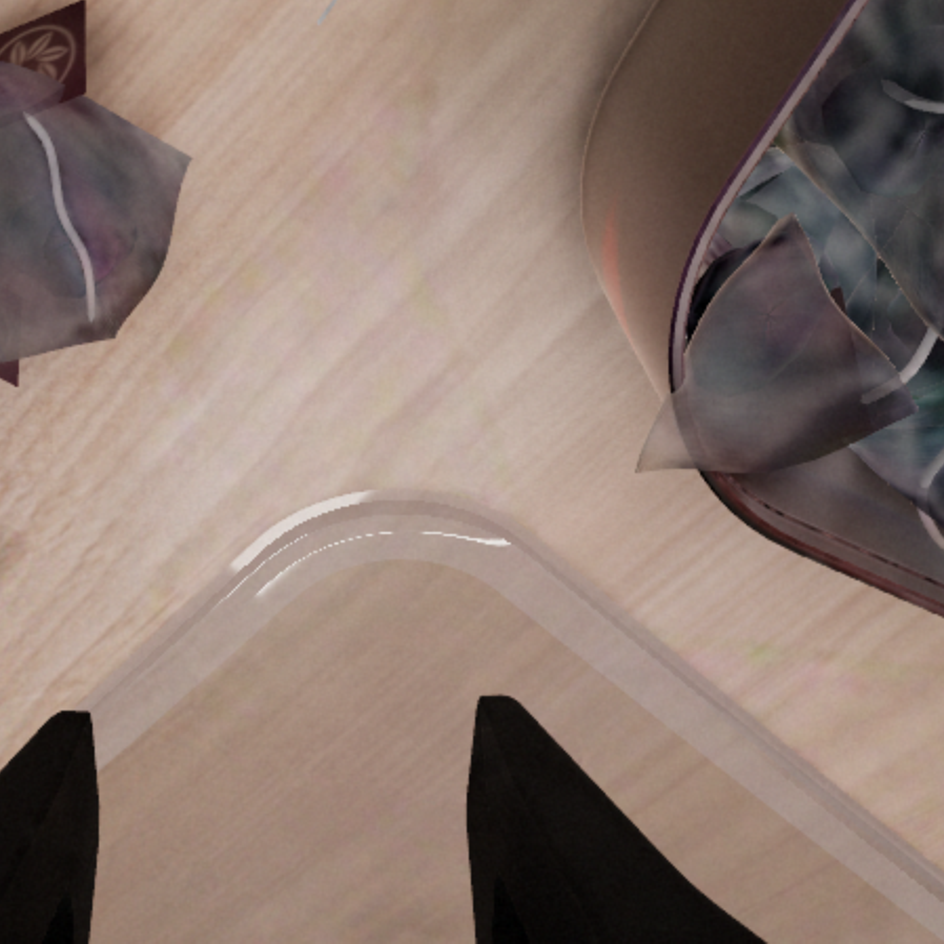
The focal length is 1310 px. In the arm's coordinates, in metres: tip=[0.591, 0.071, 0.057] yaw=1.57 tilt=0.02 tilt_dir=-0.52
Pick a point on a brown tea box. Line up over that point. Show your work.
Brown tea box: pixel (749, 49)
Where the gripper would land: (296, 189)
Offset right in the picture ≈ 0.059 m
Offset up in the picture ≈ 0.039 m
Picture right, in the arm's axes = (cos(yaw), sin(yaw)) = (cos(1.57), sin(1.57)) = (0.001, 1.000)
Picture up, in the arm's axes = (-sin(yaw), cos(yaw)) = (-1.000, 0.001)
Move = offset right * picture right + offset up * picture up = 0.059 * (0.001, 1.000) + 0.039 * (-1.000, 0.001) = (-0.039, 0.059) m
Target = tip + move = (0.591, 0.071) + (-0.039, 0.059) = (0.552, 0.130) m
Length of the move = sqrt((-0.039)^2 + 0.059^2) = 0.071 m
Lined up before the move (within 0.02 m)? 0.071 >= 0.02, so no
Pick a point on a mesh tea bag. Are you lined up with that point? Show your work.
Mesh tea bag: pixel (40, 226)
Where the gripper would land: (296, 189)
Offset right in the picture ≈ -0.041 m
Offset up in the picture ≈ 0.002 m
Picture right, in the arm's axes = (cos(yaw), sin(yaw)) = (cos(1.57), sin(1.57)) = (0.001, 1.000)
Picture up, in the arm's axes = (-sin(yaw), cos(yaw)) = (-1.000, 0.001)
Move = offset right * picture right + offset up * picture up = -0.041 * (0.001, 1.000) + 0.002 * (-1.000, 0.001) = (-0.002, -0.041) m
Target = tip + move = (0.591, 0.071) + (-0.002, -0.041) = (0.589, 0.030) m
Length of the move = sqrt((-0.002)^2 + (-0.041)^2) = 0.041 m
Lined up (within 0.02 m)? 0.041 >= 0.02, so no
